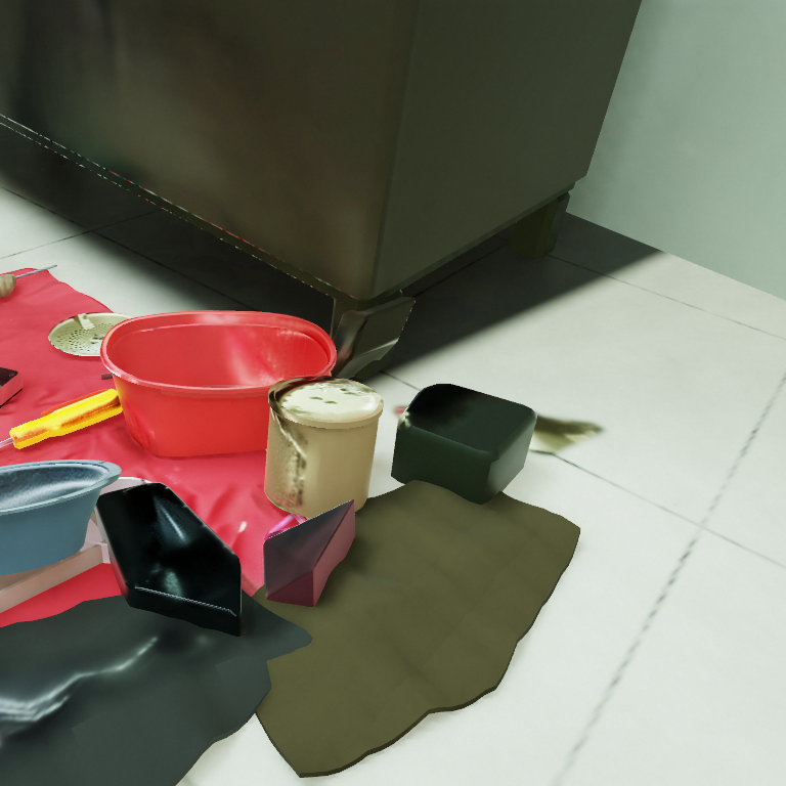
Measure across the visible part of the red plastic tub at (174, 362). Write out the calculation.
Actual size: about 16.9 cm
Edge pixels: (116, 389), (330, 372)
Size in pixels = sqrt((330 - 116)^2 + (389 - 372)^2) = 215 px
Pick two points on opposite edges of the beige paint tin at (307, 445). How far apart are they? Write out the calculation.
Actual size: about 8.1 cm
Edge pixels: (267, 444), (374, 449)
Size in pixels = sqrt((374 - 267)^2 + (449 - 444)^2) = 107 px
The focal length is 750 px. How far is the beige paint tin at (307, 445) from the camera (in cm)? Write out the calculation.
Depth = focal length * actual size / size in pixels = 750 * 8.1 / 107 = 56.8 cm
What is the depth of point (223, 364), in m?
0.693
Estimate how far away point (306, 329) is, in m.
0.677
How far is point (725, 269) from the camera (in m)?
1.037
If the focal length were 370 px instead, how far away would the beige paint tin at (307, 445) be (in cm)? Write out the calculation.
Depth = focal length * actual size / size in pixels = 370 * 8.1 / 107 = 28.0 cm
